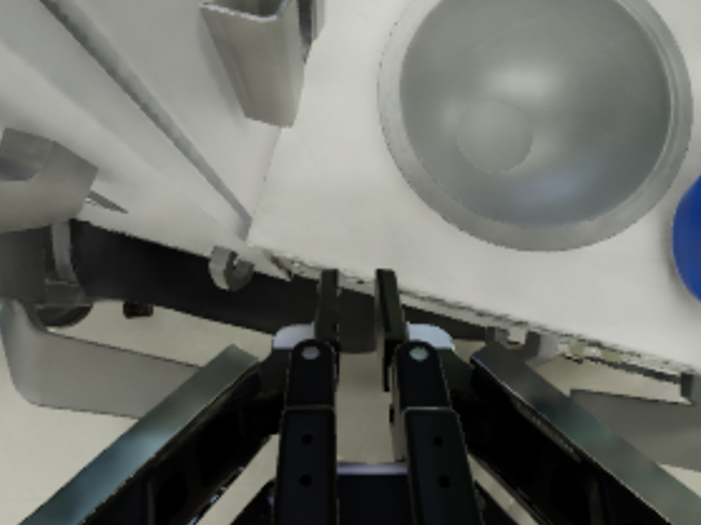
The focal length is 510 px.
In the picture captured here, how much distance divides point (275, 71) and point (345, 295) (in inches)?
21.36

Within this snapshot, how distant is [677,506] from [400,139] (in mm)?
190

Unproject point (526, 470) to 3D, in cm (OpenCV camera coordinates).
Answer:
(4.2, 4.9, 12.7)

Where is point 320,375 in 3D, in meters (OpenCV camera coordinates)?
(-0.008, 0.027, 0.126)

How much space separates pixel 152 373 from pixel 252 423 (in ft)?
1.25

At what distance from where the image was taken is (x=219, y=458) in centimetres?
13.0

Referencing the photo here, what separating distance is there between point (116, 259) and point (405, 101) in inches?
20.45

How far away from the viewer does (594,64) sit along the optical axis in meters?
0.30

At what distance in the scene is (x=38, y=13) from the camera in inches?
2.78

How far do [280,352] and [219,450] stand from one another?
28 millimetres

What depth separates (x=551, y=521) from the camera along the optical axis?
12.5cm

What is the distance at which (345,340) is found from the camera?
26.54 inches

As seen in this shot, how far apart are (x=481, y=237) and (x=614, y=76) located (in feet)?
0.45

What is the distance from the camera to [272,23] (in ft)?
0.38

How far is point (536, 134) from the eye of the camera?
1.066 ft

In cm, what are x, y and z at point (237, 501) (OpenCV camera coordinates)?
(-23.8, 48.6, 108.8)

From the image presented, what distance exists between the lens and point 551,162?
318 millimetres

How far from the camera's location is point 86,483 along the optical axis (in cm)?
10.0
